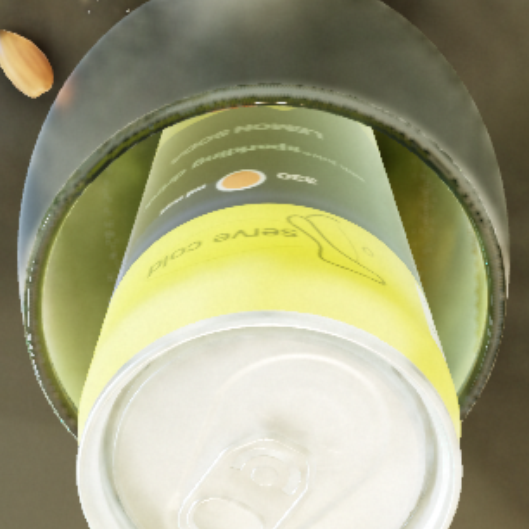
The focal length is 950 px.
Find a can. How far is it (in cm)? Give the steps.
Location: (313, 498)
Edges: (89, 365), (447, 365)
Size in the image = 447 - 89 = 358 px
True size ≈ 5.0 cm
Depth = focal length · true size / size in the image = 950 · 5.0 / 358 = 13.3 cm
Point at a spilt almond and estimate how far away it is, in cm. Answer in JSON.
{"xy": [12, 59], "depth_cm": 24.9}
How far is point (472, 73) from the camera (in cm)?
25.6
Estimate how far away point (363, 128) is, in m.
0.215
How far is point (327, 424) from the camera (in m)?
0.132
